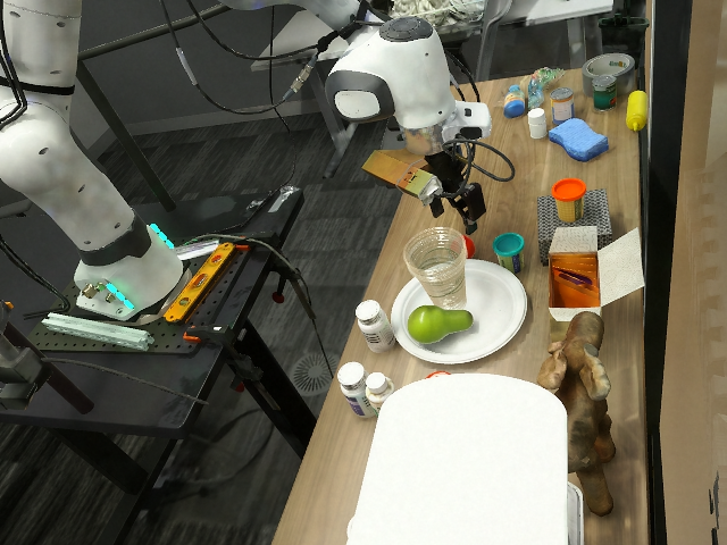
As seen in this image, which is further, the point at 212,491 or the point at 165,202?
the point at 212,491

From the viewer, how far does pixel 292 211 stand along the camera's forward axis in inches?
48.82

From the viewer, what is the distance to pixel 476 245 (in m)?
1.067

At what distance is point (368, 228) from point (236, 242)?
1.815m

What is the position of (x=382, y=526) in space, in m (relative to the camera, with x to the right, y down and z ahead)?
(0.014, 0.186, 0.432)

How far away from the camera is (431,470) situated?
45.2 cm

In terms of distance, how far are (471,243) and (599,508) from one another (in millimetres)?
485

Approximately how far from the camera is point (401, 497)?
44.3 centimetres

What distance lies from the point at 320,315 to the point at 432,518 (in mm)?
2202

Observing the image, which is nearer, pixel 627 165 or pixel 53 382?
pixel 53 382

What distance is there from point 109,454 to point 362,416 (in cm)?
153.0

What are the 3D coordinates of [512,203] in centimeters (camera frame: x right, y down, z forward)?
(28.3, -13.0, 111.8)

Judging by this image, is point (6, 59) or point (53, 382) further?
point (53, 382)

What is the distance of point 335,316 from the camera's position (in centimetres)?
258.1

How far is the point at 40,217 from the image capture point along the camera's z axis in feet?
5.236

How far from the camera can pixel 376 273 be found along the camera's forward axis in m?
1.095

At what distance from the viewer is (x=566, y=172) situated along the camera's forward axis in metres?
1.137
